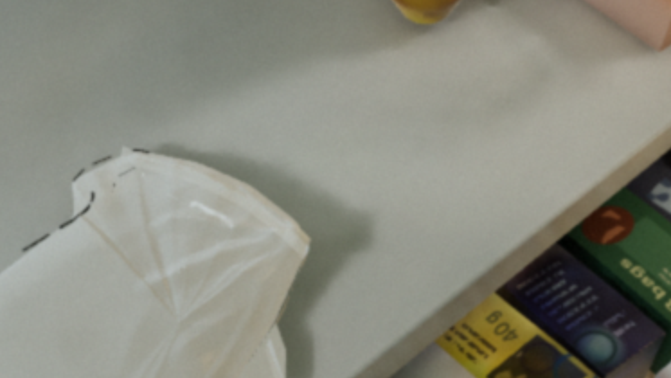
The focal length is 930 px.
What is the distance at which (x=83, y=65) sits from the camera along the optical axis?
2.163 ft

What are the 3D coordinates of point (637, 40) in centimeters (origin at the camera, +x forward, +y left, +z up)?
(65.6, -21.9, 10.8)

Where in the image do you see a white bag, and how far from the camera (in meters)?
[161, 351], 0.469 meters

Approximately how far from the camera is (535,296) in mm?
680

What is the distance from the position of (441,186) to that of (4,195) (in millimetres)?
267

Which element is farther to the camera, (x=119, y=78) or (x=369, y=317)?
(x=119, y=78)

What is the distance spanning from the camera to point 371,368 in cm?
50.6

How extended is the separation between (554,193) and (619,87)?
0.361 feet

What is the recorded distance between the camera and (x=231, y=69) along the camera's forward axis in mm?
652

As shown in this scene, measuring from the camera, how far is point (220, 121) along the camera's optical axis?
0.621 meters

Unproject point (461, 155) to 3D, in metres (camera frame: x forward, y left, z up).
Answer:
(0.593, -0.081, 0.021)

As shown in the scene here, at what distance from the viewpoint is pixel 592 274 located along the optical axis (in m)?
0.690

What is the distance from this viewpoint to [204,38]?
673mm

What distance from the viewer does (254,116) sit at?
2.042ft

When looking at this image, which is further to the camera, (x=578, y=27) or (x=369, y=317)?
(x=578, y=27)

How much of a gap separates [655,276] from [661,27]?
0.186 metres

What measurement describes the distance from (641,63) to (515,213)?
168 millimetres
